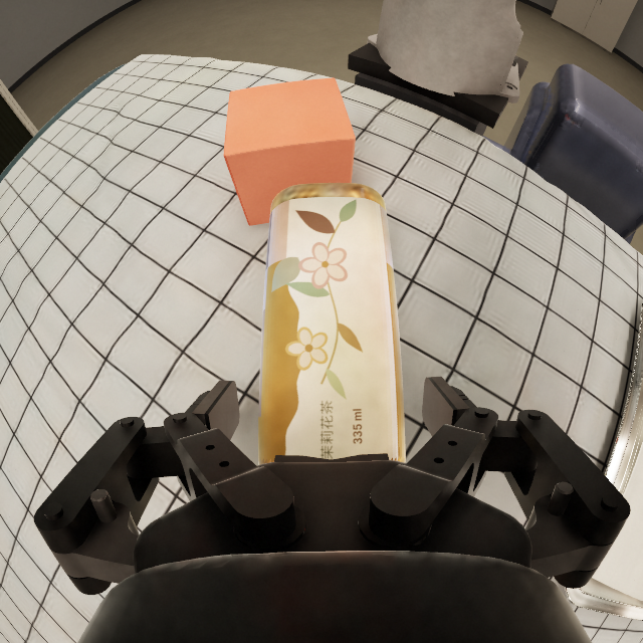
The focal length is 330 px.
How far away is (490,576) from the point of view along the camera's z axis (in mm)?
22

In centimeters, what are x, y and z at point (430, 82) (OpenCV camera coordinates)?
(10.5, -23.0, 25.1)

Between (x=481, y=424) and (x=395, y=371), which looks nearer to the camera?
(x=481, y=424)

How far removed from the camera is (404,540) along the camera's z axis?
0.051 metres

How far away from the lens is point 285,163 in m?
0.169

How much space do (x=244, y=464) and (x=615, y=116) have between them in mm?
528

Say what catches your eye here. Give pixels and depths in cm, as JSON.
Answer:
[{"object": "orange cube box", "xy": [311, 120], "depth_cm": 16.3}, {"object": "yellow drink bottle", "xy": [315, 253], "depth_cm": 14.0}]

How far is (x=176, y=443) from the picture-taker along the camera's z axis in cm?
8.6

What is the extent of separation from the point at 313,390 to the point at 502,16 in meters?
0.342

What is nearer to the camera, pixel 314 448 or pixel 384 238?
pixel 314 448

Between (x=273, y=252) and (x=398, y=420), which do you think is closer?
(x=398, y=420)

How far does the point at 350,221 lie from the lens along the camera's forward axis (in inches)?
5.72

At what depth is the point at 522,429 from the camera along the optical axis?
89mm

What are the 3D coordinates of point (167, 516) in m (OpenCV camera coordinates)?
(-0.033, 0.042, 0.058)

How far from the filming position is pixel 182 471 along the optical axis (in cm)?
9.8

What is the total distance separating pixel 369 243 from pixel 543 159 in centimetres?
38.6

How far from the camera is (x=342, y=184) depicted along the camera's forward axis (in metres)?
0.153
